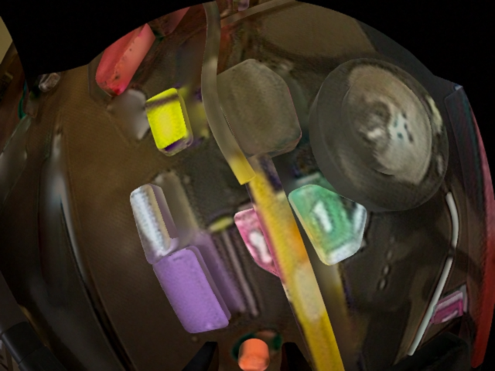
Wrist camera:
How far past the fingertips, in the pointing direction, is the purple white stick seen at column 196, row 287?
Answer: Roughly 0.6 cm
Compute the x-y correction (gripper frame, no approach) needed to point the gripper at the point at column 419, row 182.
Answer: Right: 6.8 cm, then up: 7.2 cm
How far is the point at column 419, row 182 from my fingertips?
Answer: Roughly 9.9 cm
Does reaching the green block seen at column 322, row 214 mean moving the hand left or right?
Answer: Right
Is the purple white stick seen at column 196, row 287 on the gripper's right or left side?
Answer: Left
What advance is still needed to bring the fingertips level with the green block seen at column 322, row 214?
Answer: Roughly 1.6 cm
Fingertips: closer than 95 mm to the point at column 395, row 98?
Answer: No
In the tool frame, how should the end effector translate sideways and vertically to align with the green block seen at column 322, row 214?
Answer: Right: 2.7 cm, then up: 5.8 cm
